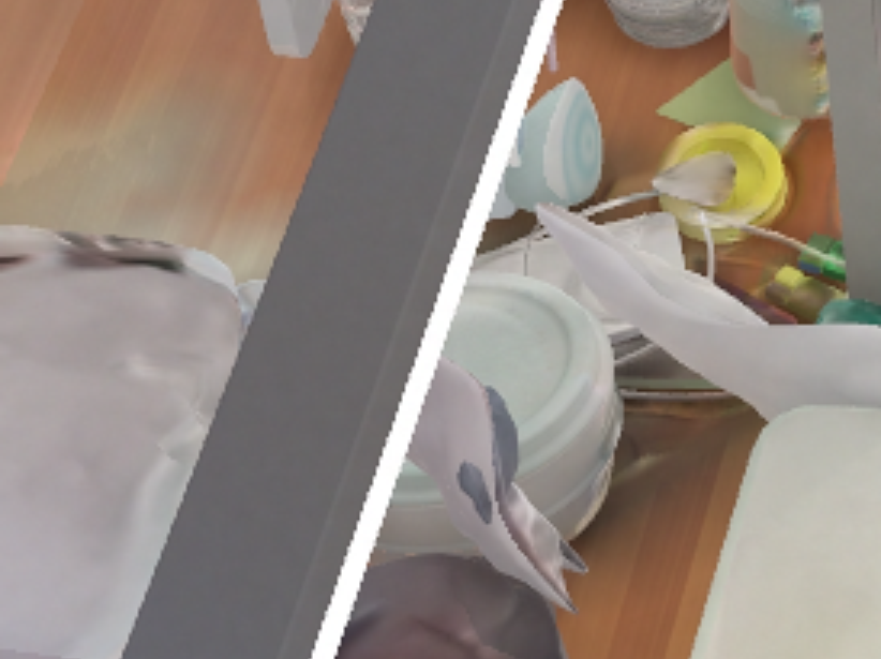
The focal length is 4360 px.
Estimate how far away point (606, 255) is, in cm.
198.2
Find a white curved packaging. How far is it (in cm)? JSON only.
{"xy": [860, 364], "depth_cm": 202.5}
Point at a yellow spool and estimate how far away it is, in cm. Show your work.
Position in the image: (734, 165)
Opposite edges: (659, 203), (780, 163)
Size in the image = sqrt((780 - 659)^2 + (203 - 163)^2) = 127 px
Physical size: about 6.7 cm
Depth = focal length * physical size / size in the image = 4360 * 6.7 / 127 = 230.0 cm
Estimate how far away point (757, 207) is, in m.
2.26
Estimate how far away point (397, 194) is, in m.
1.27
